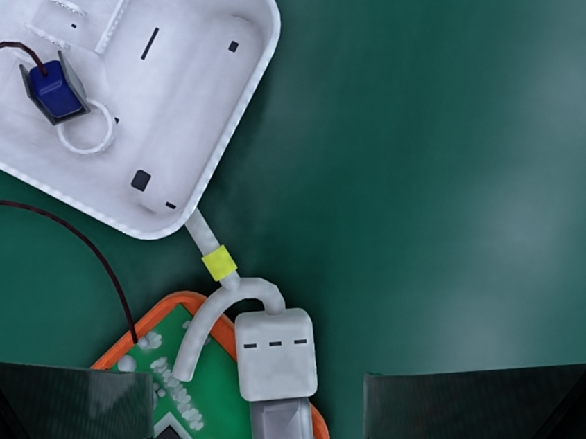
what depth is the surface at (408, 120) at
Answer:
About 0.152 m.
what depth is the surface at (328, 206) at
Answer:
About 0.153 m.
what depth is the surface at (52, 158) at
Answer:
About 0.141 m.
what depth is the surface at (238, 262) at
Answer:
About 0.153 m.
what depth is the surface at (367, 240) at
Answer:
About 0.154 m.
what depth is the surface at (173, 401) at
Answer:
About 0.146 m.
